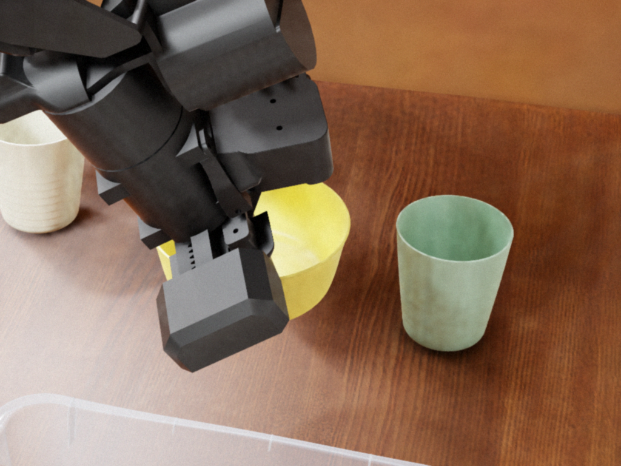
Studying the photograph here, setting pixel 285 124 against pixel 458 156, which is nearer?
pixel 285 124

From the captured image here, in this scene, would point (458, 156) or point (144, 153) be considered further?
point (458, 156)

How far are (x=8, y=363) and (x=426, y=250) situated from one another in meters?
0.287

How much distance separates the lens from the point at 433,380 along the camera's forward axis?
1015 mm

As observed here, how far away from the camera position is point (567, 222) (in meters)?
1.170

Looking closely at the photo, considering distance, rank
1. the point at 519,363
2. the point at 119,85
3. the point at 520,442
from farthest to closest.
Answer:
the point at 519,363, the point at 520,442, the point at 119,85

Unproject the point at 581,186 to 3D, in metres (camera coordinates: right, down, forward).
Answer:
(0.211, -0.036, 1.211)

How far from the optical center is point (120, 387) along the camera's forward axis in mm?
998

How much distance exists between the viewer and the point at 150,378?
1006 millimetres

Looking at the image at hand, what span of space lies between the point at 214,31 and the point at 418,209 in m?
0.356

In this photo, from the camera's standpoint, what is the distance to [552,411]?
995 millimetres

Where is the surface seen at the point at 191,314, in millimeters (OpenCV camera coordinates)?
(-58, 40, 763)

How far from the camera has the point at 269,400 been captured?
0.993 m

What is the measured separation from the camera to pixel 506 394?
100.7cm

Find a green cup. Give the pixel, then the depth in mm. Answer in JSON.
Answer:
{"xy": [450, 239], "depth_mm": 1055}

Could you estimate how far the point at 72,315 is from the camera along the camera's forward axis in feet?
3.463

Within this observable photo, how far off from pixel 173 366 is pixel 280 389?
0.239ft

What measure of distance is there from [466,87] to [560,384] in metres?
0.371
